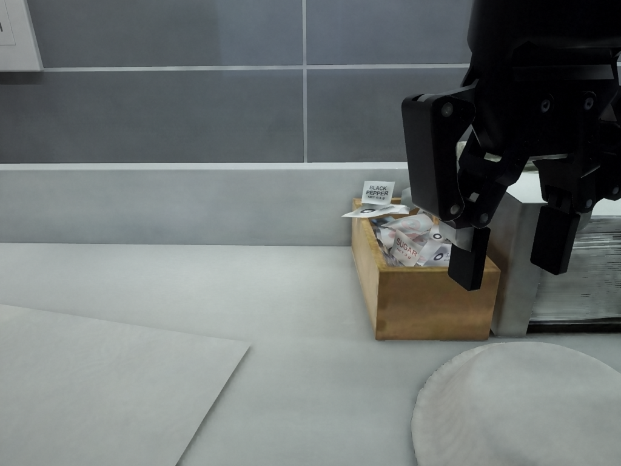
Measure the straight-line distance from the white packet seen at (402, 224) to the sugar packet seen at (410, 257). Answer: About 0.069 m apart.
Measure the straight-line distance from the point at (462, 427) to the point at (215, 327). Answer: About 0.203 m apart.
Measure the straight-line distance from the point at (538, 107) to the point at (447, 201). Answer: About 0.058 m apart.
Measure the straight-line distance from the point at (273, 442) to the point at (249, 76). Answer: About 0.353 m apart.
